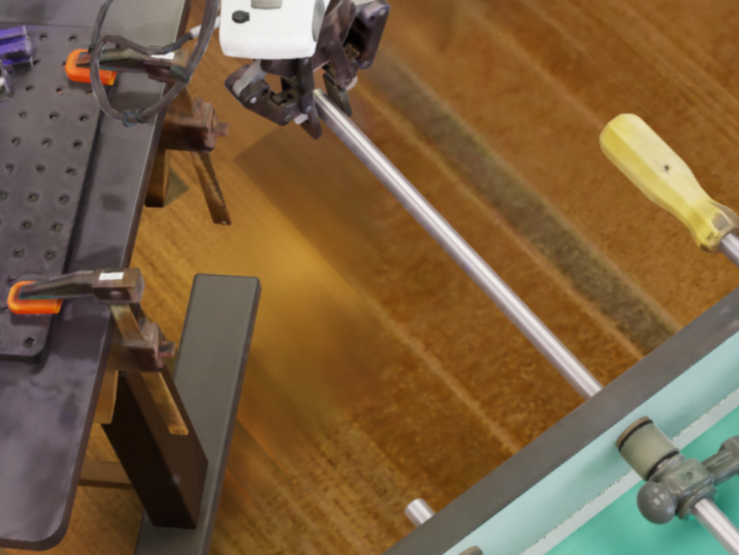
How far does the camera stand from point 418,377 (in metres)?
2.536

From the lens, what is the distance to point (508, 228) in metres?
2.618

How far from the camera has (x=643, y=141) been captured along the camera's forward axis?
5.455 feet

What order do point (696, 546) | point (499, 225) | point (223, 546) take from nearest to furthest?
1. point (696, 546)
2. point (223, 546)
3. point (499, 225)

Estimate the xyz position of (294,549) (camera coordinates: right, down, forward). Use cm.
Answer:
(-8.1, 29.1, 245.1)

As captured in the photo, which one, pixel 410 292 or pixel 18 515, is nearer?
pixel 18 515

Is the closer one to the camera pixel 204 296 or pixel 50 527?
pixel 50 527

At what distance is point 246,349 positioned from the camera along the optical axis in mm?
2479

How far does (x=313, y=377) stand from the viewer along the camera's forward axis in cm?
255.1

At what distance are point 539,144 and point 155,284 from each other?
474 mm

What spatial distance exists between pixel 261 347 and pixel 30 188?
0.794 m

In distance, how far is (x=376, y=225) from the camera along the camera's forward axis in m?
2.640

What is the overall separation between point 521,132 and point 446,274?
0.678 feet

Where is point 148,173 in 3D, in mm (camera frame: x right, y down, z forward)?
(-177, -83, 1834)

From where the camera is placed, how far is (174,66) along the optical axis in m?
1.507

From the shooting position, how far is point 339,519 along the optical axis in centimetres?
246.2

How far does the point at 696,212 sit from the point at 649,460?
197 mm

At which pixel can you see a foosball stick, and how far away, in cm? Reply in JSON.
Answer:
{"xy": [664, 173], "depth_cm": 164.8}
